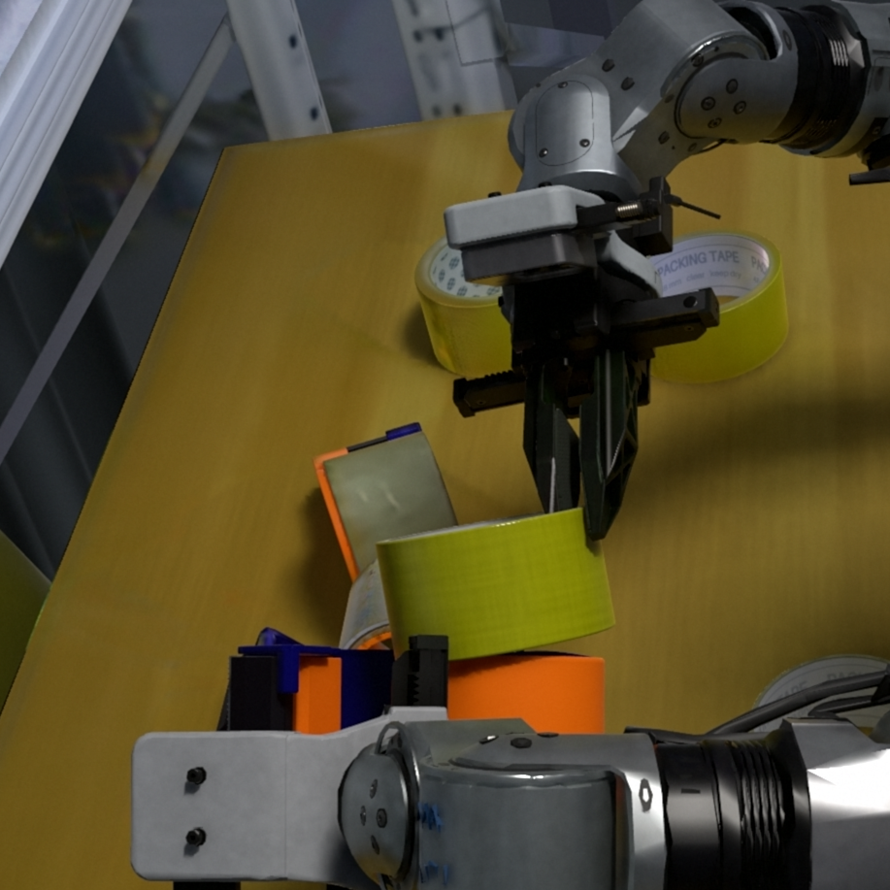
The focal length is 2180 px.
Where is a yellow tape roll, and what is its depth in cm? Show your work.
Pixel: (492, 601)
Edge pixels: (386, 606), (605, 567)
Size in pixels = √((605 - 386)² + (606 - 567)²) = 222 px
Actual size ≈ 8.4 cm
Distance from the camera = focal length · actual size / size in pixels = 2180 · 8.4 / 222 = 82.5 cm
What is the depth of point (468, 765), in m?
0.608
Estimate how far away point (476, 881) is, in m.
0.596
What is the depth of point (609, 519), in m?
0.814
